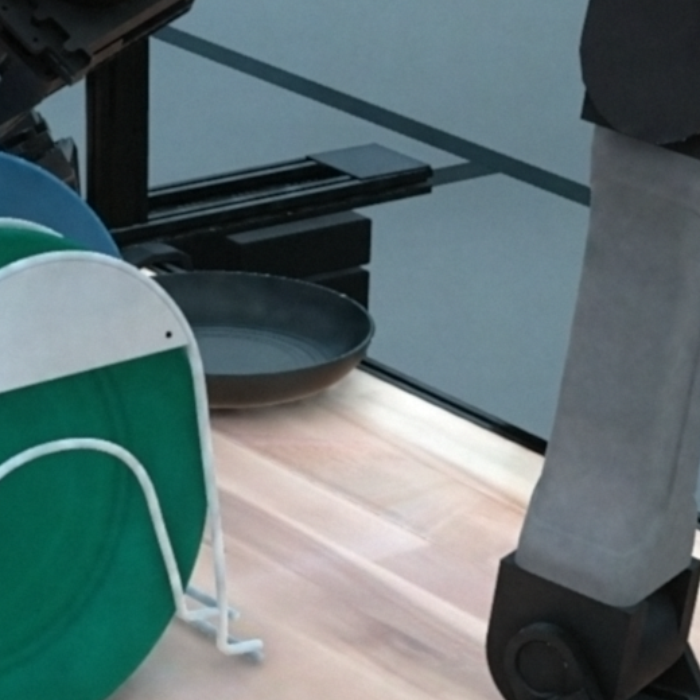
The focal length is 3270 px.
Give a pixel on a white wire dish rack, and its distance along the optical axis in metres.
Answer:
(45, 319), 1.524 metres

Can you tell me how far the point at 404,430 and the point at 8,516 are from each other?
0.429m

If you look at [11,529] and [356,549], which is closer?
[11,529]

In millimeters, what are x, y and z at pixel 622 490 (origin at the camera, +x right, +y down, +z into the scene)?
(109, 56, 1308)

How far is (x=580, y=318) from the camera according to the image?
1.298 m

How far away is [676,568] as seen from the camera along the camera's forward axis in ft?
4.421

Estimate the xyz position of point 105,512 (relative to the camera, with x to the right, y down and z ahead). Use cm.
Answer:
(-12.2, 8.1, 163.2)

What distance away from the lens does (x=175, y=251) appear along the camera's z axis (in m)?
2.252

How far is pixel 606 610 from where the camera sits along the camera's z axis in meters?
1.319

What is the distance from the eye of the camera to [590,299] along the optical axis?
1293 millimetres

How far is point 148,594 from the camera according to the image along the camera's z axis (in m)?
1.629

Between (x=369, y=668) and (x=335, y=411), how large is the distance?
0.361 m

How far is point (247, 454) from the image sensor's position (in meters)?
1.930

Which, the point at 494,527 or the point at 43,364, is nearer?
the point at 43,364

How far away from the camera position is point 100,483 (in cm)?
162.9

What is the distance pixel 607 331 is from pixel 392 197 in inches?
44.04

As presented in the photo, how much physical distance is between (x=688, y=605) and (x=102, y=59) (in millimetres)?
354

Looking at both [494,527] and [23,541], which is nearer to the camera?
[23,541]
